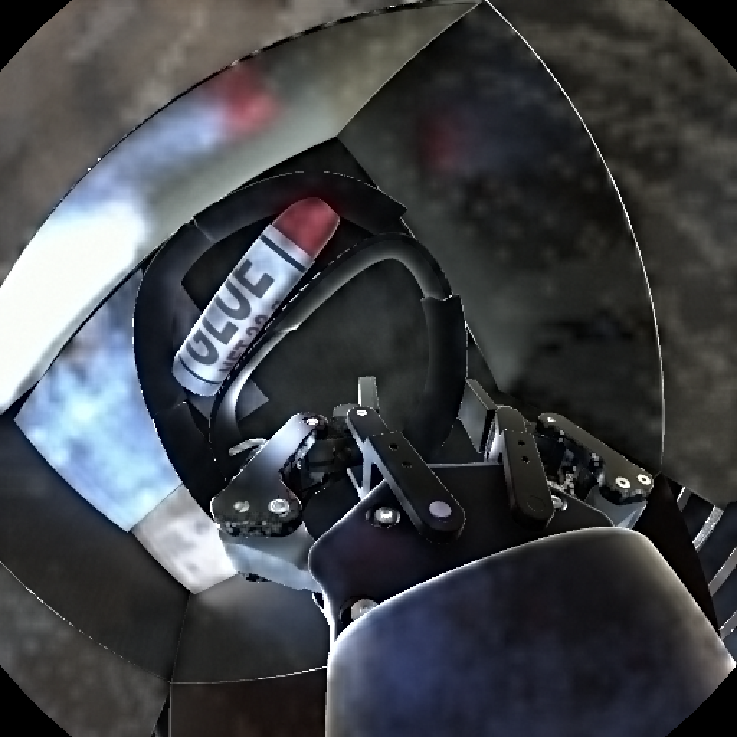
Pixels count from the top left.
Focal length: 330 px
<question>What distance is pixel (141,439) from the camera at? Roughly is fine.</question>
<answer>18 cm</answer>
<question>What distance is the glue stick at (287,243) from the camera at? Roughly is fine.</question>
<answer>15 cm</answer>
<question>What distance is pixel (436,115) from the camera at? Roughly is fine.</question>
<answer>10 cm</answer>
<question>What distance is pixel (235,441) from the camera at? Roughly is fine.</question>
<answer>20 cm</answer>
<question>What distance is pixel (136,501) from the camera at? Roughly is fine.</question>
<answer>18 cm</answer>
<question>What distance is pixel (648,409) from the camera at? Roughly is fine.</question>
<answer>11 cm</answer>
